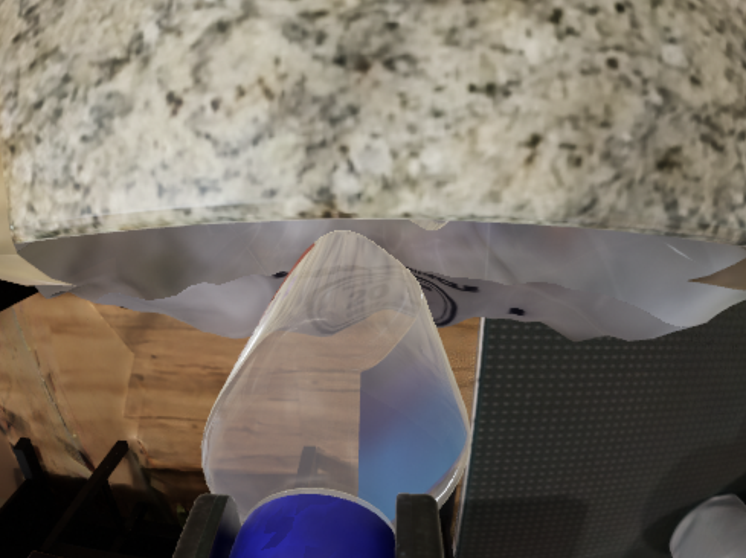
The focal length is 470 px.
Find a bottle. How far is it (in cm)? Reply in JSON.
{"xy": [340, 362], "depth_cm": 9.4}
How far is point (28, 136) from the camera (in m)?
0.121
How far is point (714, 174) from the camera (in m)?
0.123
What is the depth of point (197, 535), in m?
0.068
